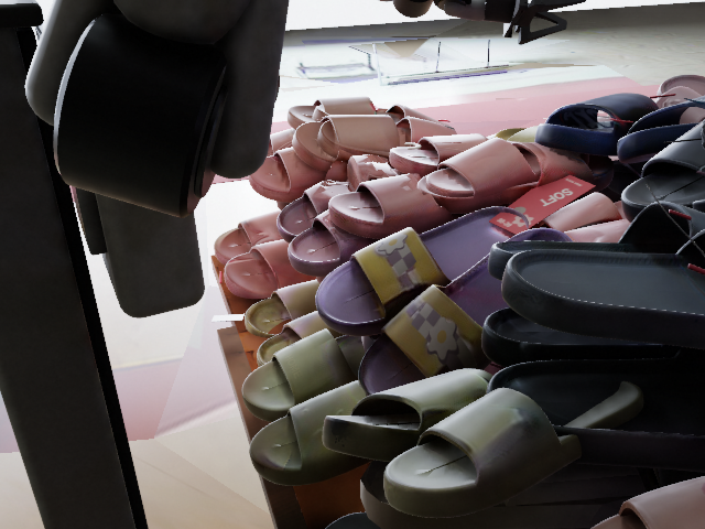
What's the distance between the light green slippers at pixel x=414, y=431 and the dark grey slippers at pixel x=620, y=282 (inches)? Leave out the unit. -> 7.2
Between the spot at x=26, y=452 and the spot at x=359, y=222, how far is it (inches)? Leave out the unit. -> 18.0
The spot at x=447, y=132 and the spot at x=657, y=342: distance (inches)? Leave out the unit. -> 24.0
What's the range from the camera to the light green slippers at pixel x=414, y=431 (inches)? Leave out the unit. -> 19.7
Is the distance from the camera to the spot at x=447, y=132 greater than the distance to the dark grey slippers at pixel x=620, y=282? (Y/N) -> Y
